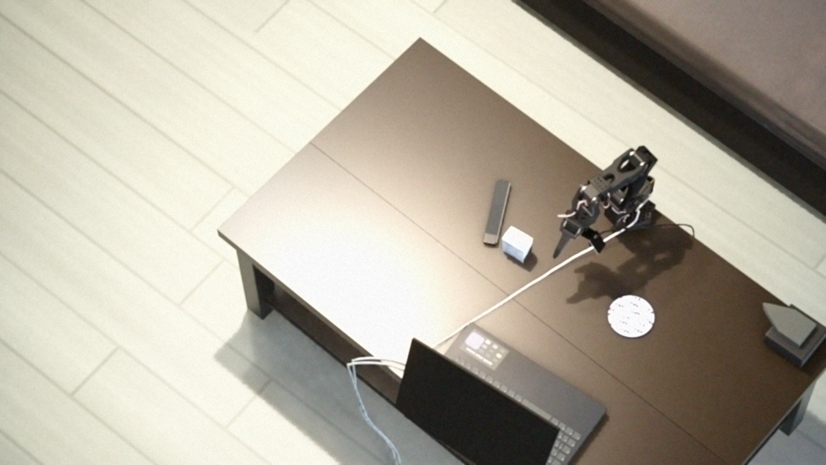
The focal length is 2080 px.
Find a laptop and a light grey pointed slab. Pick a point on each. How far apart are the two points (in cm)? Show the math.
Laptop: pixel (466, 394), depth ≈ 428.3 cm
Light grey pointed slab: pixel (794, 330), depth ≈ 449.8 cm
Offset in the image plane ≈ 72.2 cm
Depth offset = 449.8 − 428.3 = 21.5 cm
Straight-line distance = √(offset in the image plane² + depth offset²) = √(72.2² + 21.5²) = 75.3 cm
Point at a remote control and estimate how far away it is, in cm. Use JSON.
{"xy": [498, 210], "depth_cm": 470.1}
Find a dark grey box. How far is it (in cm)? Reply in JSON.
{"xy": [782, 349], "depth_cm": 450.4}
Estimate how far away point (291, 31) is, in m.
5.44
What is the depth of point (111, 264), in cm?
512.0
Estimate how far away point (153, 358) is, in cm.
499.5
